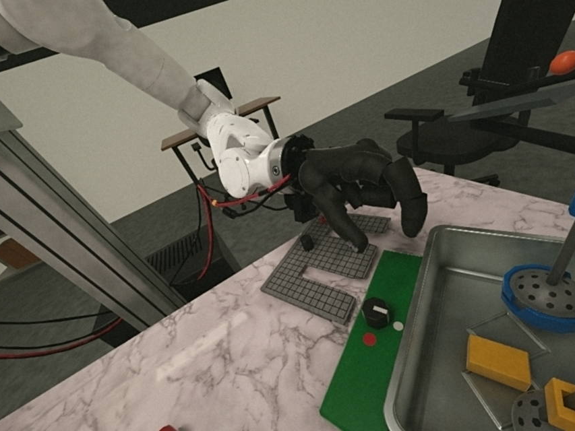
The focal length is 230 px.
**What distance is the yellow rectangular block located at <494, 367> from the camera at? A rough figure will do.**
20 cm

**Now determine: the perforated dome utensil located at <536, 287> or the grey grid panel located at <310, 291>, which is farther from the camera?**
the grey grid panel

**Let me know the depth of point <405, 296>. A rough figure will do.**
30 cm

**how far the yellow rectangular block located at <494, 367> from point <405, 296>
A rough figure will do.**
11 cm

**What is the depth value of point <102, 318>? A rough figure will do.**
67 cm

**Give the depth of point <284, 163> relative to the camera. A rough figure will do.**
29 cm

**how far between the perforated dome utensil located at <536, 287> and the grey grid panel located at <310, 291>
A rough figure will do.**
27 cm

